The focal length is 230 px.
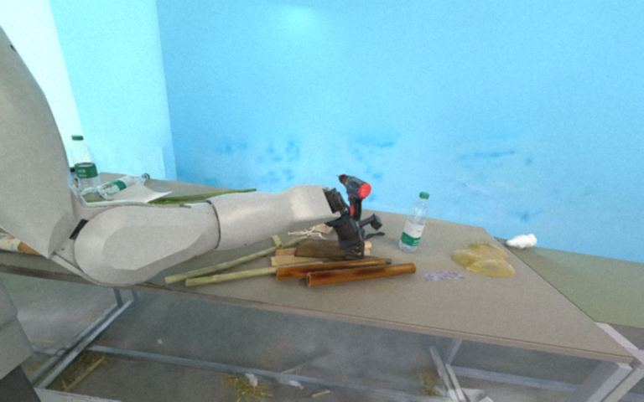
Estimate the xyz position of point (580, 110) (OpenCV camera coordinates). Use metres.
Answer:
(1.500, -0.523, 1.341)

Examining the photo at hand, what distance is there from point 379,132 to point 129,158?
5.721ft

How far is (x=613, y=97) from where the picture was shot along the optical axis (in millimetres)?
1306

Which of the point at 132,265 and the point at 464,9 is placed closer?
the point at 132,265

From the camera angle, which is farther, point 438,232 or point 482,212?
point 482,212

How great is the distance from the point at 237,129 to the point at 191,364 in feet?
4.304

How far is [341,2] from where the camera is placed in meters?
1.219

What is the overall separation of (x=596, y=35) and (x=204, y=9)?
2.088m

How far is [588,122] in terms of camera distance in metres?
1.362

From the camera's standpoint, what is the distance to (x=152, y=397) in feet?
3.297

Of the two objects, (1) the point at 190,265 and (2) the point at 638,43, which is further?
(2) the point at 638,43

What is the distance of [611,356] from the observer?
0.544 m

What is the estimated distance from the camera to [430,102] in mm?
1373

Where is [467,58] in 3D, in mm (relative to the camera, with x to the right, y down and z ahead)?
(804, -790, 1278)

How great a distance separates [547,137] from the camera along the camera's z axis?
1.406 meters

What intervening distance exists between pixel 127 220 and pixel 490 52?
1.734 m

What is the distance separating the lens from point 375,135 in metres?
1.464
